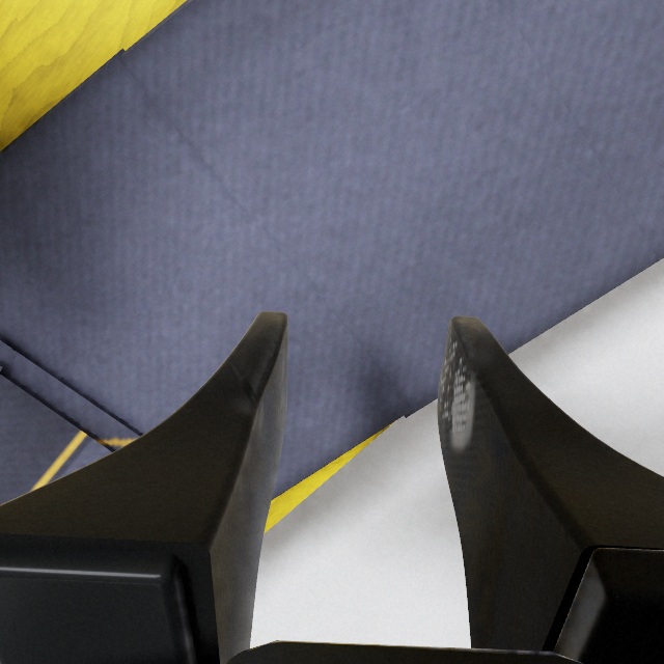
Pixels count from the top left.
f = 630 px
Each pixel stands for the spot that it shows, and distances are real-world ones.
the spot at (199,380) to the spot at (215,10) dist = 4 inches.
farthest of the spot at (215,10) and the spot at (280,286) = The spot at (280,286).
the spot at (199,380) depth = 7 inches.
